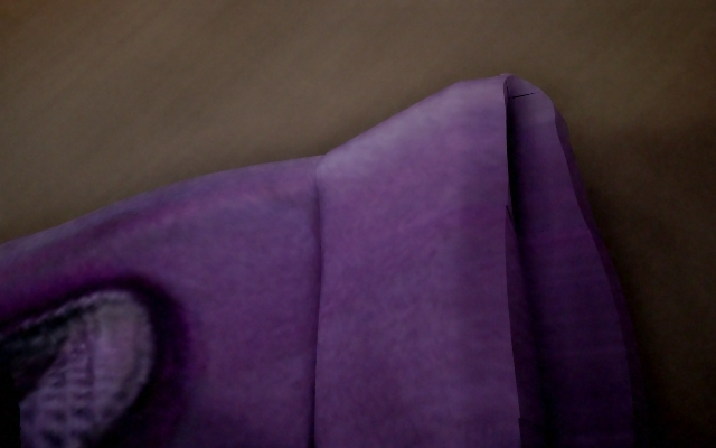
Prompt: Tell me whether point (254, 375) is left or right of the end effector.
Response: left

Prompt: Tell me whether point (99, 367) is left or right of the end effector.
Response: left

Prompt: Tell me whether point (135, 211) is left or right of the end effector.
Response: left

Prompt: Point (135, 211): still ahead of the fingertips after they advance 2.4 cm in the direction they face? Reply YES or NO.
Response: YES

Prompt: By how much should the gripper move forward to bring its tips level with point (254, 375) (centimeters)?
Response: 2.4 cm

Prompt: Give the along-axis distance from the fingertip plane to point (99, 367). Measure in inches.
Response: 1.1 in

